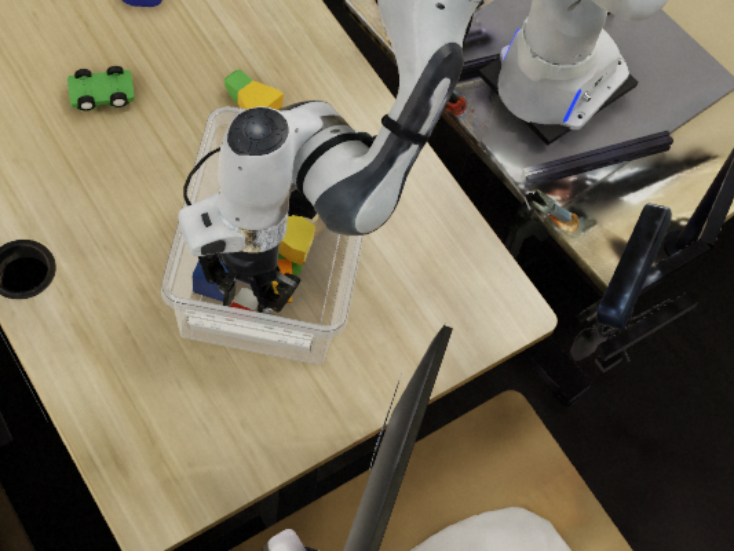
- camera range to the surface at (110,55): 1.9 meters
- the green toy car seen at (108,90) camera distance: 1.9 meters
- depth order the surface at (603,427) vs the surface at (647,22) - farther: the surface at (603,427)
